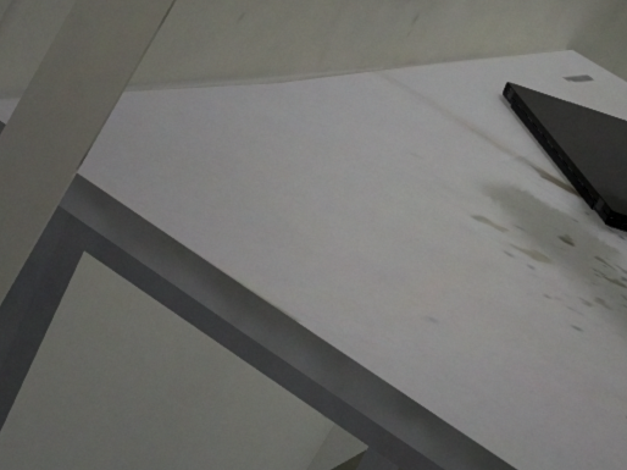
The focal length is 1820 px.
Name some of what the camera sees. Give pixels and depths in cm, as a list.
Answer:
- black closed laptop (609, 171): 166.0 cm

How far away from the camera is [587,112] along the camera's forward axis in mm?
1831

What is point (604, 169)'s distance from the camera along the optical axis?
5.451ft

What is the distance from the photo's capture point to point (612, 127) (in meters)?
1.82

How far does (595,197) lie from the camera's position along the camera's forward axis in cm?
158.2

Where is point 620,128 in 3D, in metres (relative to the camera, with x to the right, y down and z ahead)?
(0.310, -0.107, 1.824)

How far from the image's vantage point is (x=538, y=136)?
1718mm

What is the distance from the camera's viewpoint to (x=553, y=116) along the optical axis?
1.76 metres

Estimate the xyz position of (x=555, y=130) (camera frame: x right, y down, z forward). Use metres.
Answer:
(0.231, -0.100, 1.721)

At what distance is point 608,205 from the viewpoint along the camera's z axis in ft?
5.12

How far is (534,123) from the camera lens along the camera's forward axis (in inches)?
68.24
